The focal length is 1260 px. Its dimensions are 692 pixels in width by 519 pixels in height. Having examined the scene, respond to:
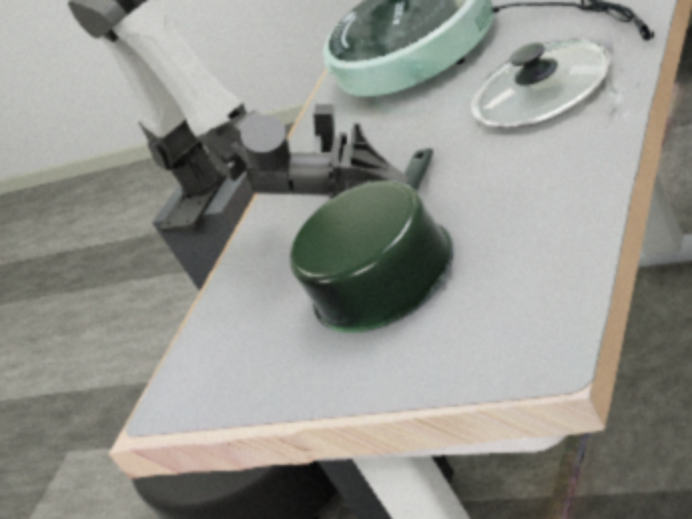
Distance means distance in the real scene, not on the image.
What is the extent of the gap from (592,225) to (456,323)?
0.19m

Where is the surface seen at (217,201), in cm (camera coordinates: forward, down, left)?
(190.6, -8.8, 19.4)

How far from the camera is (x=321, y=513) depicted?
244.5cm

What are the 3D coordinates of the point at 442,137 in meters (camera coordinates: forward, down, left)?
(1.740, -0.168, -0.132)

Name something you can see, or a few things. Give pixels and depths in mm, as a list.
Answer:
- dark soup pot [384, 279]: 1434 mm
- clear glass pot lid [564, 69]: 1674 mm
- induction stove [424, 39]: 1821 mm

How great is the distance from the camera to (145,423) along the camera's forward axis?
1541mm

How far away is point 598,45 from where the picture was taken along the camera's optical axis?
1704 millimetres

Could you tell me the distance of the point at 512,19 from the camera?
191.2 cm

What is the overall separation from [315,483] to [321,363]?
3.025 ft

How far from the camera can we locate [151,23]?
161.6 centimetres

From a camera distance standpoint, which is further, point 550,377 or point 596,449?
point 596,449

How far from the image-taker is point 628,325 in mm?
2456

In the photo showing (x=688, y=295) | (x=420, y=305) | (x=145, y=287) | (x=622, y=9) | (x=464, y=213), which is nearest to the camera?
(x=420, y=305)

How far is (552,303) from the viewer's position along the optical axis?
1.36 meters

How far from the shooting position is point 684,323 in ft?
7.84

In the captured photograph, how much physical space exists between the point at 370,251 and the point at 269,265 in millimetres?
283

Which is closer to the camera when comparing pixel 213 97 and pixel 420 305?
pixel 420 305

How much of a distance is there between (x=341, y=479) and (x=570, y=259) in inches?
38.46
